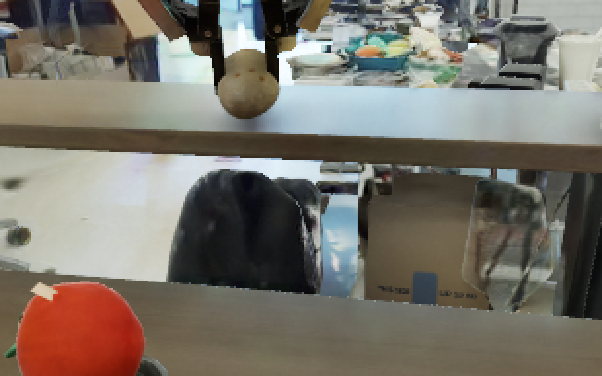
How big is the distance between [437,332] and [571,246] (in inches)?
33.58

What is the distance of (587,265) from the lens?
1.124 meters

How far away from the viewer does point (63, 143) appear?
0.437 meters

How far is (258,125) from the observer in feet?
1.387

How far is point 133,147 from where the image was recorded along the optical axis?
0.427 meters

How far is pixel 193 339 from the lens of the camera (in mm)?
441

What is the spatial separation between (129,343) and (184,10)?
0.207 meters

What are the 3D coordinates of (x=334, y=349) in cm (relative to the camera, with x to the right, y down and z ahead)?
(2.0, 9.7, 42.7)

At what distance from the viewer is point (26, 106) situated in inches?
19.30

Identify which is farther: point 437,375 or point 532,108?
point 532,108

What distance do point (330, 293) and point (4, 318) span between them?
5.081 feet

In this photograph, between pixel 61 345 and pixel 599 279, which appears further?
pixel 599 279

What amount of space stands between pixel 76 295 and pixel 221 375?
151 millimetres

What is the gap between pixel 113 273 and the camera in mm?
2115

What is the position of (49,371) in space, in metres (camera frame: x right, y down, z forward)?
(-0.093, 0.068, 0.264)

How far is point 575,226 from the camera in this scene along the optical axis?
1.191 metres
